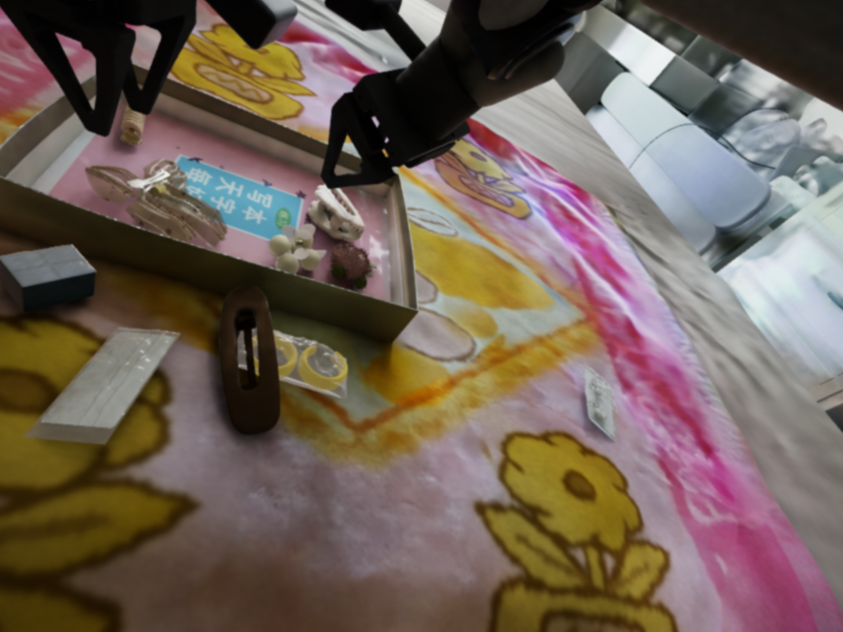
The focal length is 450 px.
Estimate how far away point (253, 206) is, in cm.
43.0
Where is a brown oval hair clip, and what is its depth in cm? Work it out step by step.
Position in the image: (248, 406)
Opposite edges: (220, 363), (277, 357)
Size in the image = √((277 − 220)² + (363 − 357)²) = 57 px
Physical size ≈ 3.5 cm
Depth = focal length × physical size / size in the image = 450 × 3.5 / 57 = 27.6 cm
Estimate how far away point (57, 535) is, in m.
0.205
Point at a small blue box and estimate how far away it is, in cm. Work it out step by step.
Position in the image: (64, 274)
Opposite edges: (43, 249), (53, 305)
Size in the image = √((53 − 43)² + (305 − 249)²) = 57 px
Physical size ≈ 3.5 cm
Depth = focal length × physical size / size in the image = 450 × 3.5 / 57 = 27.6 cm
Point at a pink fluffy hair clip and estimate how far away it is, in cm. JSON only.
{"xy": [353, 259], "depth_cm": 40.2}
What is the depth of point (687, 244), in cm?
102.0
